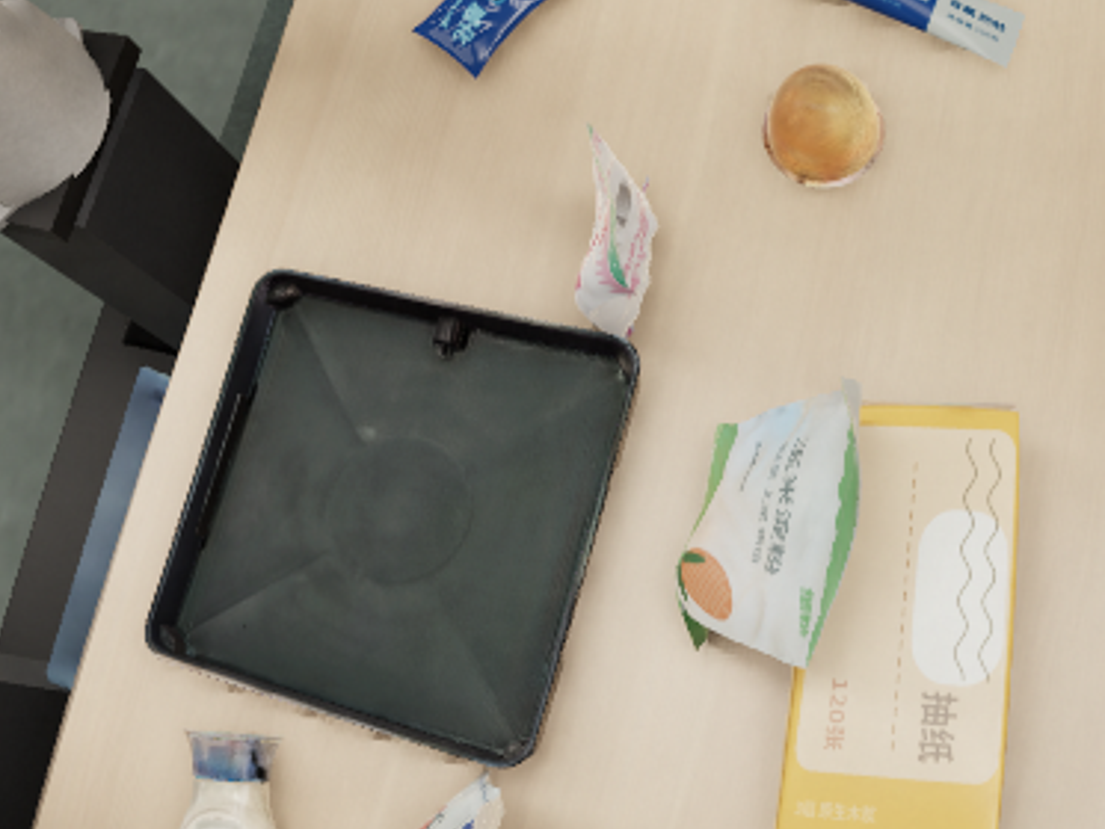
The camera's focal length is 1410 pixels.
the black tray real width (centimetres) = 27.3
